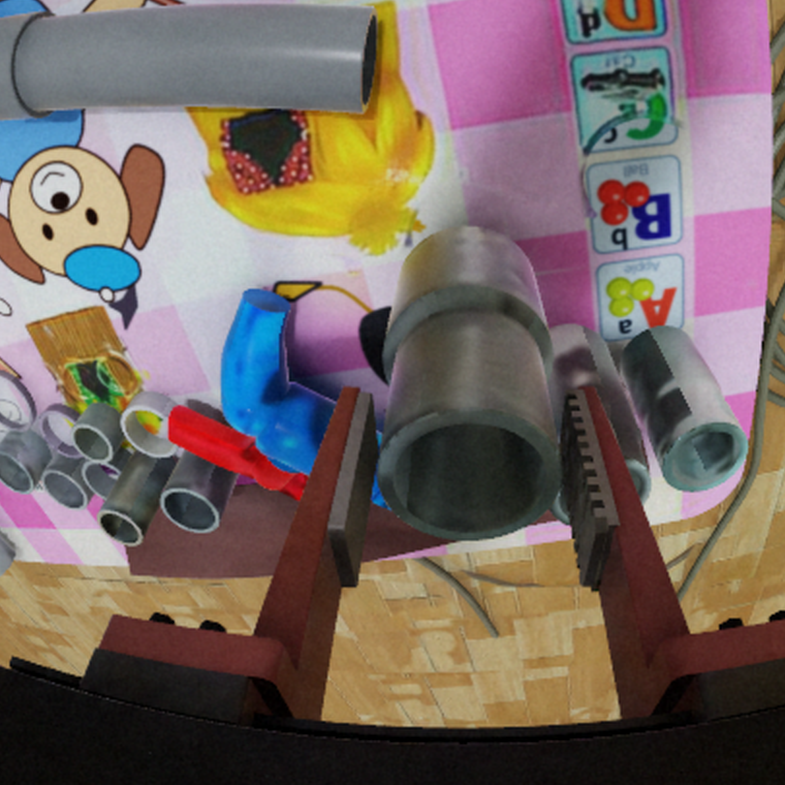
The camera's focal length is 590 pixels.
**Question:** I want to know how far the gray pipe seen at column 200, row 39 is from the camera.
**Answer:** Approximately 14.0 cm.

**Question:** Which way is the blue plastic valve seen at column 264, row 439 from the hand, and how far along each of the hand's axes?
**Answer:** 7.6 cm to the left; 5.6 cm down; 5.8 cm forward.

**Question:** how much to nudge the hand left or right for the gray pipe seen at column 200, row 39
**Answer:** 7.4 cm to the left.

**Question:** camera image wise should i go up or down to be aiming at the gray pipe seen at column 200, row 39
**Answer:** Up.

